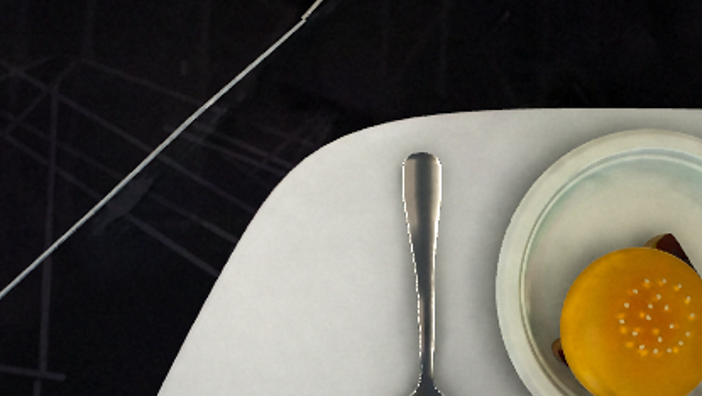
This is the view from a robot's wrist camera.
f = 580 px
Give me the range from the camera to the spot at pixel column 21, row 80. I need it in inches. Just the number.
41.8

In terms of depth, which comes first from the camera: the spot at pixel column 327, row 46 or the toy burger bun seen at column 662, row 339?
toy burger bun seen at column 662, row 339

If you measured from the camera, how much farther would the spot at pixel column 66, row 259 be than the spot at pixel column 616, row 156 in inches? Just the number.
30.4

Is the spot at pixel column 579, row 300 farther from the camera than the spot at pixel column 82, row 203? Reply YES or NO.
NO

Quick one: depth of the spot at pixel column 486, row 259 in inches? Just the number.
10.8

